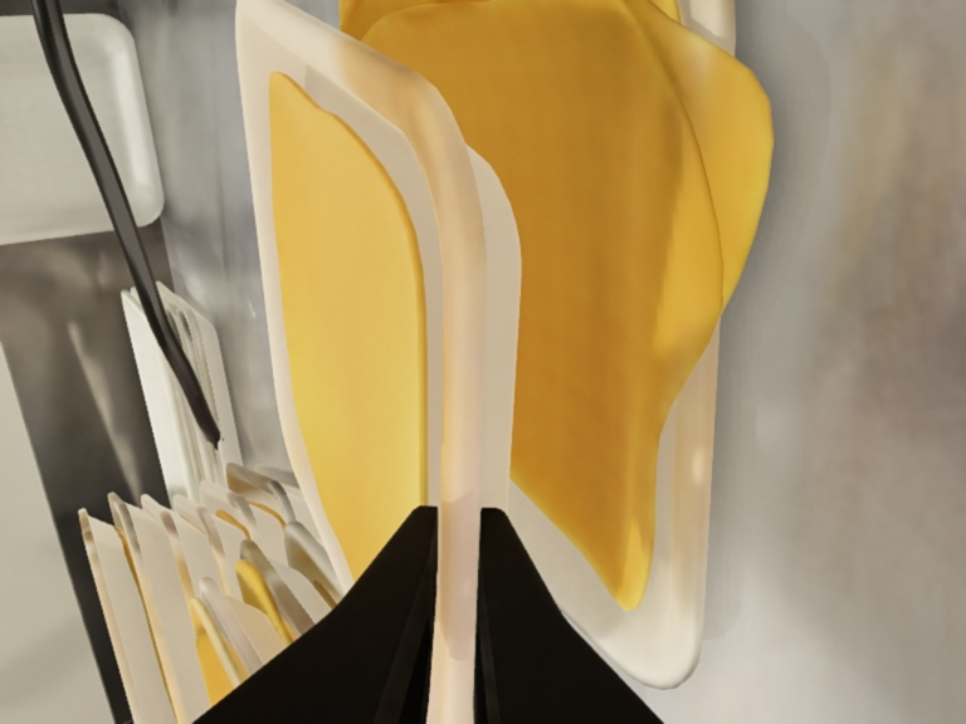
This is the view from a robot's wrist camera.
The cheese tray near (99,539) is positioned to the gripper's left.
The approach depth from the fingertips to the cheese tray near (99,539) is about 15.9 centimetres.
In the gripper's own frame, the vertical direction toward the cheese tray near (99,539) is down.
